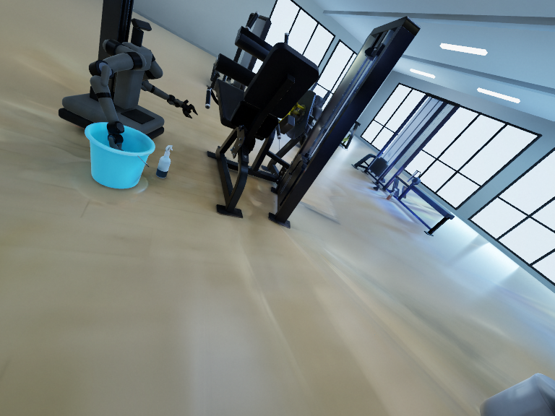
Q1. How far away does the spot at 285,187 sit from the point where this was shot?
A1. About 6.6 ft.

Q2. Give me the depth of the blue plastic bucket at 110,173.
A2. About 4.1 ft.

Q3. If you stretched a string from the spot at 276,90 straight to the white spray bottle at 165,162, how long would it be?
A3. About 2.8 ft.

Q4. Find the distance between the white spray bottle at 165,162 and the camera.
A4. About 5.1 ft.

